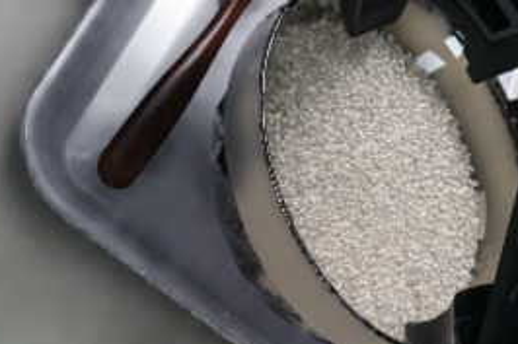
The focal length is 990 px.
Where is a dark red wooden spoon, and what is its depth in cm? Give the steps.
Location: (121, 172)
Opposite edges: (159, 78), (190, 101)
Size in the image = √((190 − 159)² + (101 − 78)²) = 39 px
Physical size ≈ 1.4 cm
Depth = focal length × physical size ÷ size in the image = 990 × 1.4 ÷ 39 = 35.5 cm
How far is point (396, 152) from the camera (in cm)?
38.0
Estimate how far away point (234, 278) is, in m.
0.374
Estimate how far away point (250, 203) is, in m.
0.307
